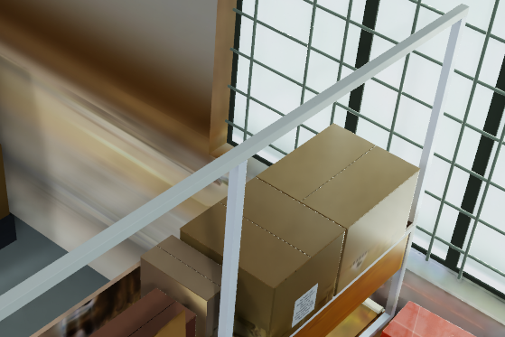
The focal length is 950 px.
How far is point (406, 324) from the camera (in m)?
3.04
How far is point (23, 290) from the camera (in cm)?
155.4
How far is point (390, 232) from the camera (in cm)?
278.4
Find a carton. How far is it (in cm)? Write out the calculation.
Position in the image: (375, 186)
Endpoints: (312, 137), (388, 249)
Span in the image = √((388 − 312)² + (249 − 137)²) = 135 px
Physical span ≈ 39.8 cm
Depth = focal length × physical span / span in the image = 950 × 39.8 / 135 = 280.1 cm
